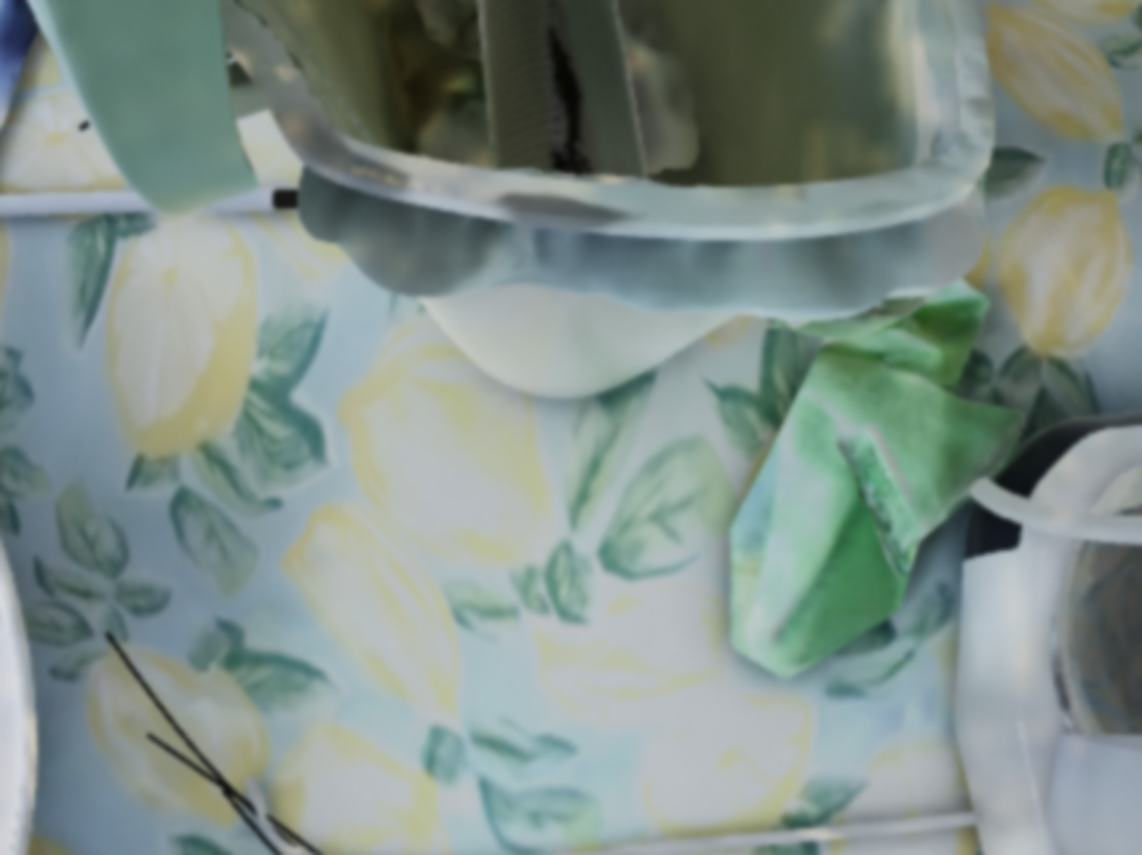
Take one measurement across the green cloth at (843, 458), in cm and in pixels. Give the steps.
Actual size ~ 7.8 cm
Opposite edges: (786, 416), (936, 528)
Apparent size = sqrt((936 - 786)**2 + (528 - 416)**2) = 187 px
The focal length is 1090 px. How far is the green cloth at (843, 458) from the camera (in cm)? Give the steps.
Depth = focal length * actual size / apparent size = 1090 * 7.8 / 187 = 45.5 cm
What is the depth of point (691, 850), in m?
0.39
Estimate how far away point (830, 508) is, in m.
0.42
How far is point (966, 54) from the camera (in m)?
0.27
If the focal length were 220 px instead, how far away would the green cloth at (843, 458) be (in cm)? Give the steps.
Depth = focal length * actual size / apparent size = 220 * 7.8 / 187 = 9.2 cm
